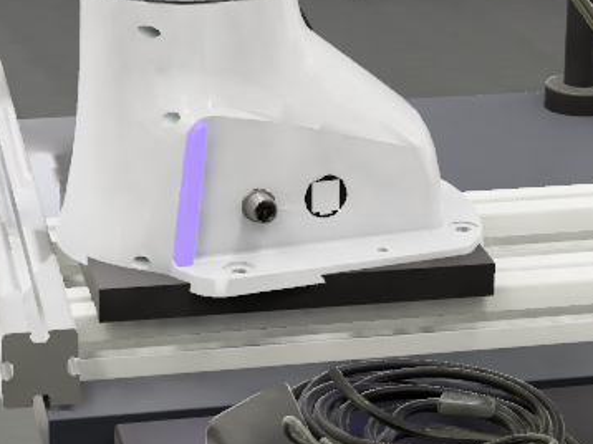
Say the depth of the point at (141, 118). Roughly is fine.
It's about 1.2 m away.

What's the distance to the point at (530, 371) from the camera position? Roughly is fine.
The camera is 1.2 m from the point at (530, 371).

Guess how far the point at (482, 130) is from the lens. Roughly is fine.
About 1.6 m.

In three-dimensional space, how far apart are the point at (141, 118) and the point at (424, 325)? Roughly is fine.
My estimate is 0.2 m.

What's the spatial distance between the point at (482, 130) and the point at (530, 371)? Roughly is fine.
Looks like 0.4 m.

